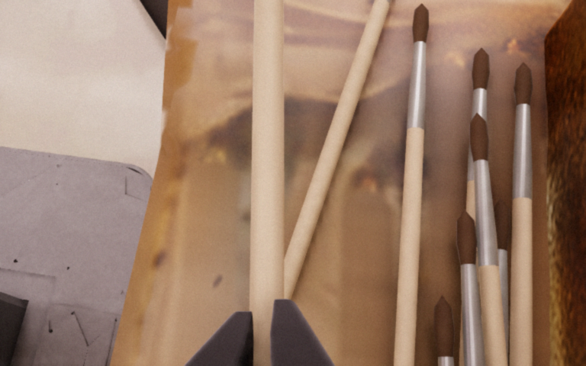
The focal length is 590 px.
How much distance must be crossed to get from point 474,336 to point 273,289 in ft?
0.309

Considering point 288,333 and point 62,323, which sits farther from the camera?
point 62,323

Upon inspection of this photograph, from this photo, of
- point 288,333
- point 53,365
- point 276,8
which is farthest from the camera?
point 53,365

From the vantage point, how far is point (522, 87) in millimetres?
207

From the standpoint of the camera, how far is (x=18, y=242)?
73.1 cm

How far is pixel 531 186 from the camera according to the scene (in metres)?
0.196

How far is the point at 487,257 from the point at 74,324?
2.041 feet

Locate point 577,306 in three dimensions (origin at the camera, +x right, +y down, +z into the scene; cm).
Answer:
(8.1, 3.5, 17.0)

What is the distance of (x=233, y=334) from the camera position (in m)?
0.084

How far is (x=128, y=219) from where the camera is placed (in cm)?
74.2

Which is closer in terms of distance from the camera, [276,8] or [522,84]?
[276,8]

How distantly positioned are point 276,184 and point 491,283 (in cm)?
9.8

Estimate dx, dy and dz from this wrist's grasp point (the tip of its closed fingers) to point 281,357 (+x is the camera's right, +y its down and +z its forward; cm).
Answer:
(0.4, -0.6, -3.1)

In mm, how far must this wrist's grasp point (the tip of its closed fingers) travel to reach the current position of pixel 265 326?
2

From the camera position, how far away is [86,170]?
2.507 feet

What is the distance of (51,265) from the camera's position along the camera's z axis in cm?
72.1

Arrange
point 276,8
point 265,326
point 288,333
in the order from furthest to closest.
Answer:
point 276,8 → point 265,326 → point 288,333

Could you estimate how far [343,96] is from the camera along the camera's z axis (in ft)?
0.677

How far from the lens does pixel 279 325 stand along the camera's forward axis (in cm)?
7.9

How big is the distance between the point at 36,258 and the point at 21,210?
6.8 centimetres

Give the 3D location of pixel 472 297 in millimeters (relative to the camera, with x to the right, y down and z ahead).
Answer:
(54, 34, 177)

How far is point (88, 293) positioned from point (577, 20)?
2.118 ft

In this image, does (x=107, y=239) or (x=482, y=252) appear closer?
(x=482, y=252)

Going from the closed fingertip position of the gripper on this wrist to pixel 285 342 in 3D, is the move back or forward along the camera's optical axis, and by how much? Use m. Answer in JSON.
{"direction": "back", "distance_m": 0.026}

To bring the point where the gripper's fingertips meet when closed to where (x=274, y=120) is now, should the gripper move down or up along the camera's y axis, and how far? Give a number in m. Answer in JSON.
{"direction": "up", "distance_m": 0.038}

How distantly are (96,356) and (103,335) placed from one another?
0.024 meters

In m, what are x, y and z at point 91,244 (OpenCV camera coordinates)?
(-0.247, 0.076, 0.730)
